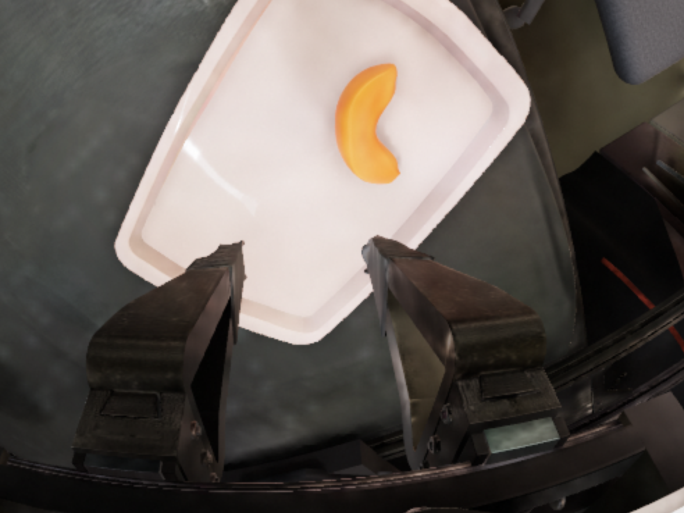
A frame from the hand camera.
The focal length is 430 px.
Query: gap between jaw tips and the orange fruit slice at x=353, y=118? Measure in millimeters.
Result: 68 millimeters
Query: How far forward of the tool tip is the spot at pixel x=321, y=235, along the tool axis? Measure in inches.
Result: 3.2 inches
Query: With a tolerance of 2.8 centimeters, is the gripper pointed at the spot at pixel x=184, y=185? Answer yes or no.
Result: no
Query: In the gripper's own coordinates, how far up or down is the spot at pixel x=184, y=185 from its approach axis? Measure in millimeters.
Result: 17 millimeters down
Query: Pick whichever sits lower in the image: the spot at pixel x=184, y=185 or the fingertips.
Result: the fingertips
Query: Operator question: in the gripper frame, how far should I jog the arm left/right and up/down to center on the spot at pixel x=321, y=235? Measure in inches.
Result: 0.5 inches to the right, 2.0 inches down
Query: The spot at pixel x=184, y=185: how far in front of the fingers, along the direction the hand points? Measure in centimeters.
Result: 8.1 centimeters
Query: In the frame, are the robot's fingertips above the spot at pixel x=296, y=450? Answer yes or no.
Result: yes
